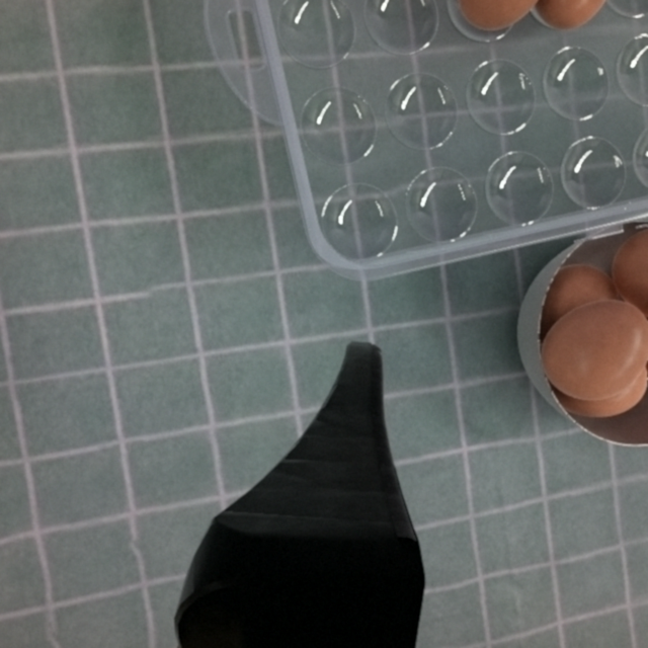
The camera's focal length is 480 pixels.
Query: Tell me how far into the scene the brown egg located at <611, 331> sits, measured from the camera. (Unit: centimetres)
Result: Around 21.7 cm.
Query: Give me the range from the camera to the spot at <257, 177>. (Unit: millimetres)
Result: Around 265 mm.
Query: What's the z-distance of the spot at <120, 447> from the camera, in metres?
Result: Around 0.259 m.
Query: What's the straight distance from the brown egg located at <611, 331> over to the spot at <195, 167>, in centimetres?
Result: Around 22.0 cm.
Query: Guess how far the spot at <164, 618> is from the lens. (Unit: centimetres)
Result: Around 26.5 cm.
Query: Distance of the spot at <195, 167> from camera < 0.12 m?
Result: No.
